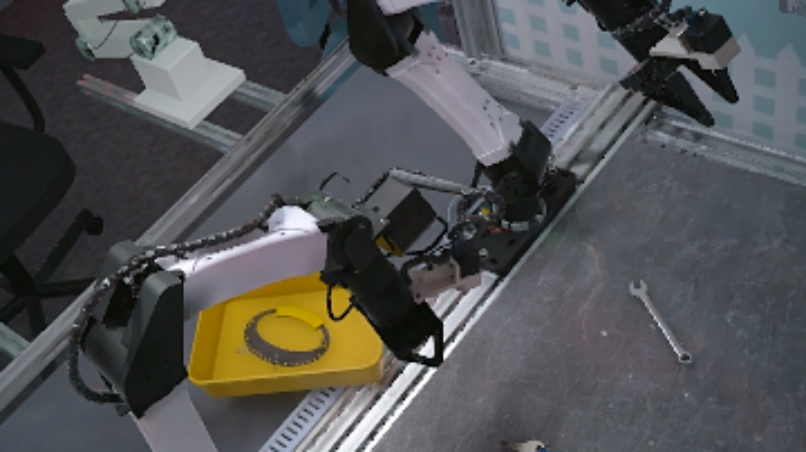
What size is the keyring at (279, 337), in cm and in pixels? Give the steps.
Actual size ~ 11.7 cm
Opposite edges: (246, 344), (326, 329)
Apparent size = sqrt((326 - 246)**2 + (344 - 329)**2) = 81 px
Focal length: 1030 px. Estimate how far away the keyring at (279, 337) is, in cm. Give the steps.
Distance = focal length * actual size / apparent size = 1030 * 11.7 / 81 = 148.8 cm
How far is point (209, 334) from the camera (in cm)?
144.1
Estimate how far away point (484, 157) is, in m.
1.335
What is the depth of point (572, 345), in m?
1.293
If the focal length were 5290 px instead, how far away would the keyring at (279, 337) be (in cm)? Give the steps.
Distance = focal length * actual size / apparent size = 5290 * 11.7 / 81 = 764.1 cm
